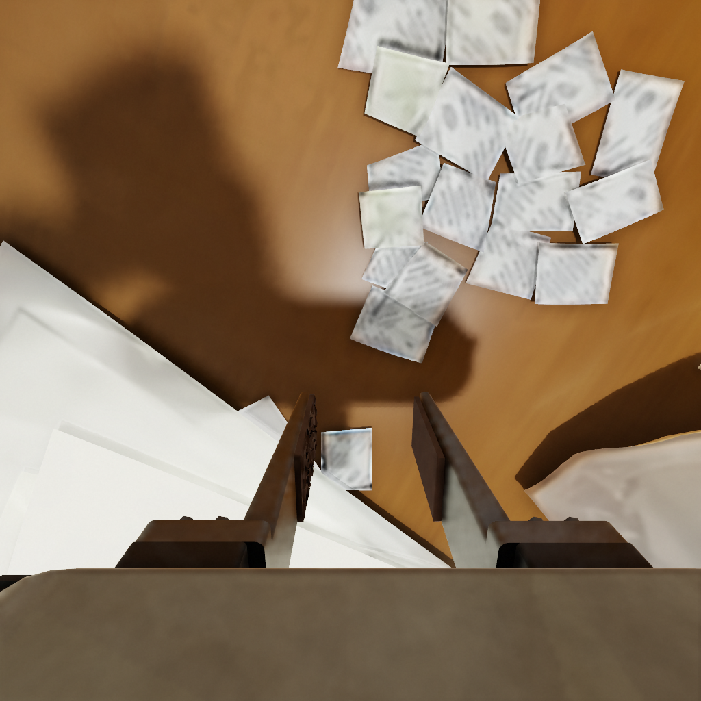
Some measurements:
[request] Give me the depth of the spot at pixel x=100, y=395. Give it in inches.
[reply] approx. 7.6 inches
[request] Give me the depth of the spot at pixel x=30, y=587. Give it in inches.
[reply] approx. 2.4 inches
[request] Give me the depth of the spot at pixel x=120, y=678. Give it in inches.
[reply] approx. 1.9 inches
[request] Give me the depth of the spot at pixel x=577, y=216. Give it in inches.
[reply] approx. 6.8 inches
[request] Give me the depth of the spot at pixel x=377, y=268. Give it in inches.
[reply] approx. 7.1 inches
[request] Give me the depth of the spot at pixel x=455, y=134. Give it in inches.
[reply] approx. 6.4 inches
